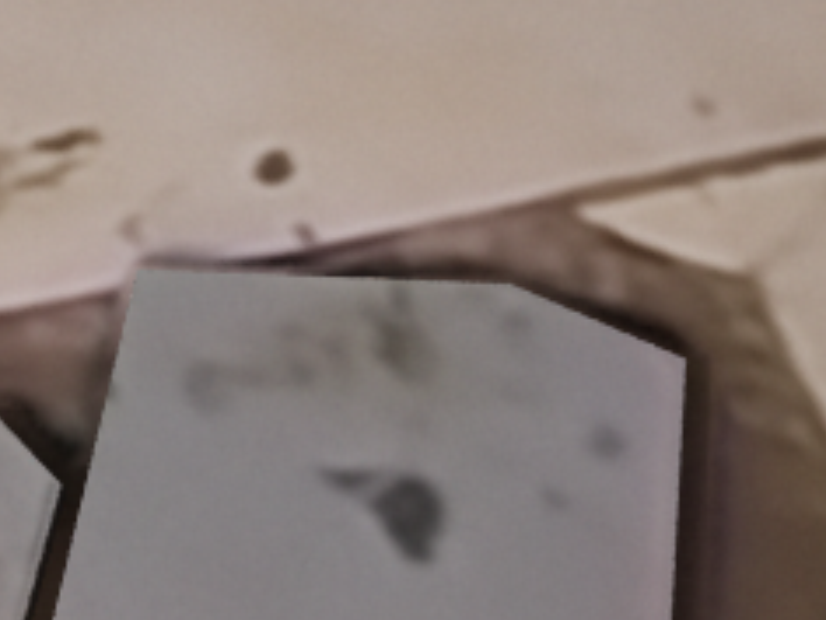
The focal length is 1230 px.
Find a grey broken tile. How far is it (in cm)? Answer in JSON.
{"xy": [288, 523], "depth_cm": 37.2}
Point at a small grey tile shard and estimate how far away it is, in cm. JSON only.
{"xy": [5, 513], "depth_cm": 37.2}
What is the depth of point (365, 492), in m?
0.376
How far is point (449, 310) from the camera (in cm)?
39.6
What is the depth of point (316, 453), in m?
0.379
